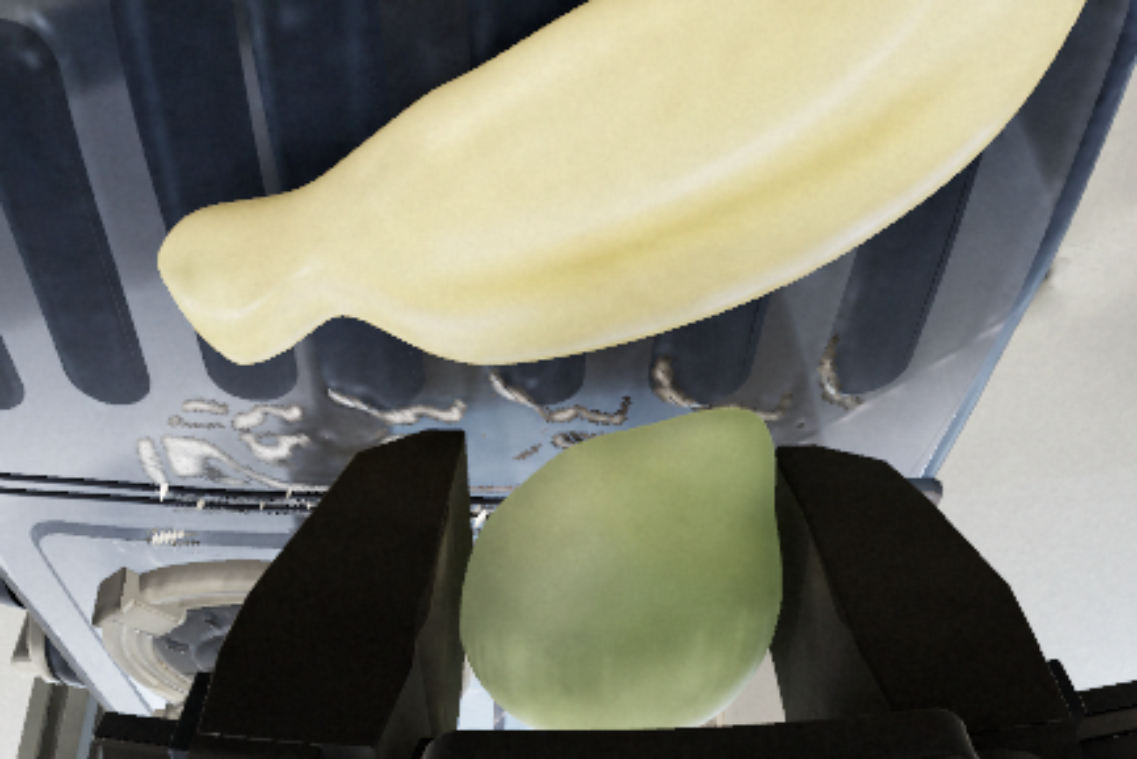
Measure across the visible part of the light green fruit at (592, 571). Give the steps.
Actual size ≈ 3.3 cm
Opposite edges: (465, 578), (782, 563)
Size in the image = √((782 - 465)² + (578 - 563)²) = 317 px
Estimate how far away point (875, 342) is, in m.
0.137
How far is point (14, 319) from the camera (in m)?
0.126
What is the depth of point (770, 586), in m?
0.097
